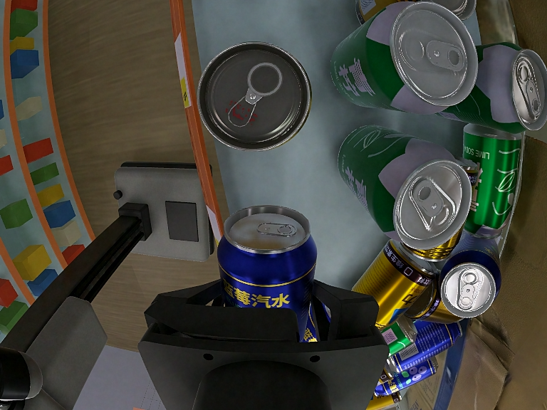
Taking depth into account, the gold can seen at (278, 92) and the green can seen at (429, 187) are 94 mm apart.
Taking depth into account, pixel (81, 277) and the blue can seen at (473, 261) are 909 mm apart.
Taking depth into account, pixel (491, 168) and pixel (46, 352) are 790 mm apart.
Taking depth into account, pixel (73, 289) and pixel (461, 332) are 920 mm apart.
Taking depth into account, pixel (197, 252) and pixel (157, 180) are 396 mm apart.
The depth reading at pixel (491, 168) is 169 mm.
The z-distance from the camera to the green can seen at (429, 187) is 116 mm.
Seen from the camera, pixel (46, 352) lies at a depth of 321 mm.
